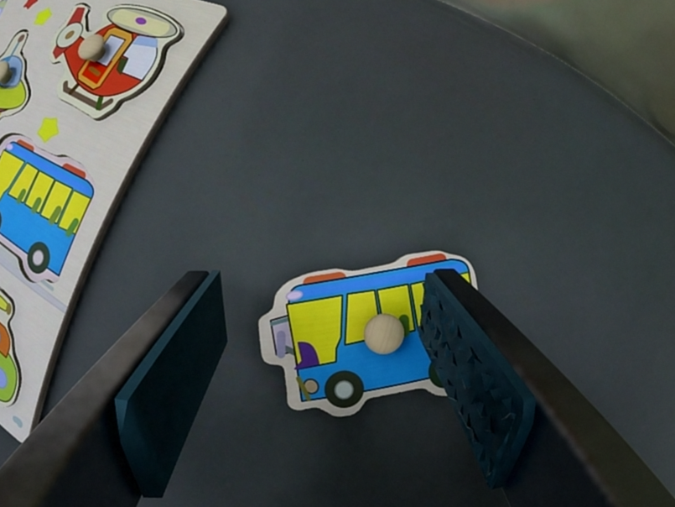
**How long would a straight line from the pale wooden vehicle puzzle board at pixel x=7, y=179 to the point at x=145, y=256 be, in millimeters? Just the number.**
89

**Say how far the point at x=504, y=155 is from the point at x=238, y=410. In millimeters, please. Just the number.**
146

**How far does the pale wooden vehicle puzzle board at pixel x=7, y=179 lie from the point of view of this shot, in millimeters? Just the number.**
130

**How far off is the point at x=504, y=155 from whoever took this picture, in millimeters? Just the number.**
146

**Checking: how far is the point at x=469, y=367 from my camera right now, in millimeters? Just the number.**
63

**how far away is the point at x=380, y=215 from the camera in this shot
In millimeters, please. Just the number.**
141

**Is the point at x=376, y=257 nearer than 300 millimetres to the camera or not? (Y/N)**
Y.

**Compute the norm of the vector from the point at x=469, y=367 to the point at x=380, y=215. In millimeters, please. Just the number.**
86

